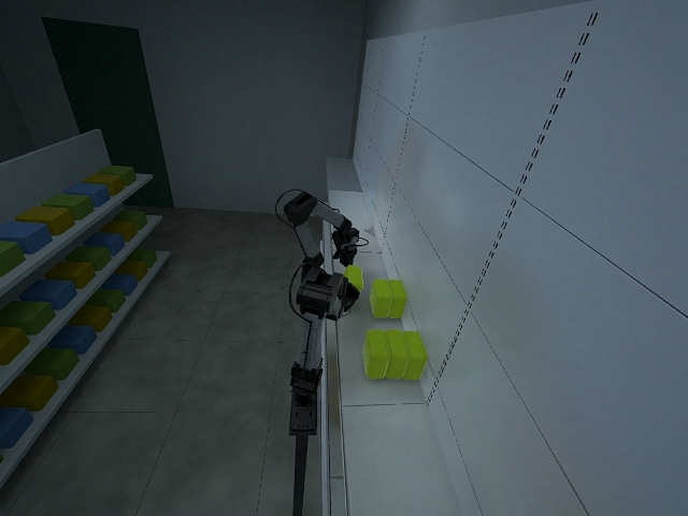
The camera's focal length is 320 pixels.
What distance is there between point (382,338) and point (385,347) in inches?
1.7 inches
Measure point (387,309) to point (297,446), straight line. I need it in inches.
23.6 inches
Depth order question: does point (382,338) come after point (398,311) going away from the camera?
no
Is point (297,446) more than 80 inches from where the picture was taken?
no
